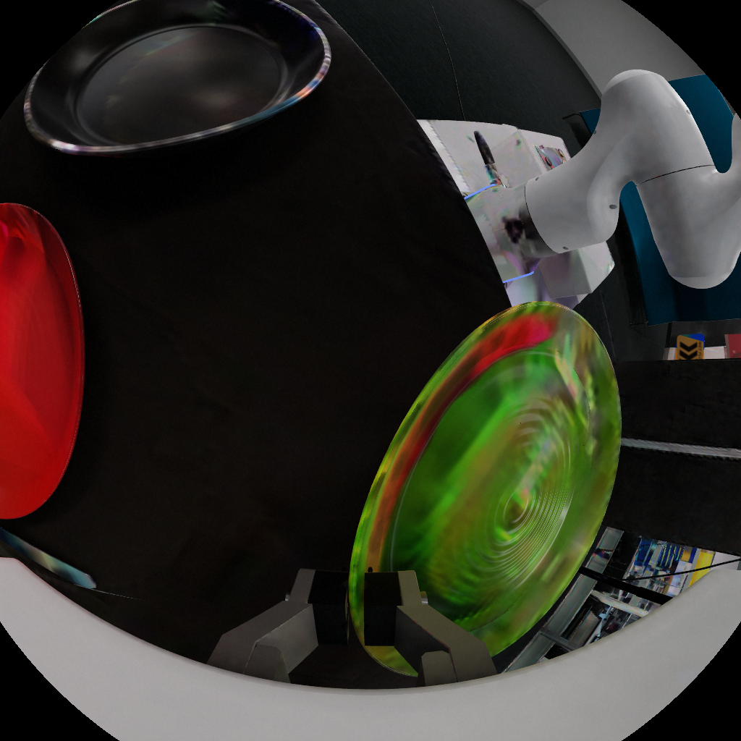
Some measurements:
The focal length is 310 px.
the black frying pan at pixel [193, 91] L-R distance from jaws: 126 millimeters left
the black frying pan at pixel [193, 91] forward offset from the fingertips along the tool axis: 60 millimeters
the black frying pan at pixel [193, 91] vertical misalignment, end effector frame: 269 millimeters up
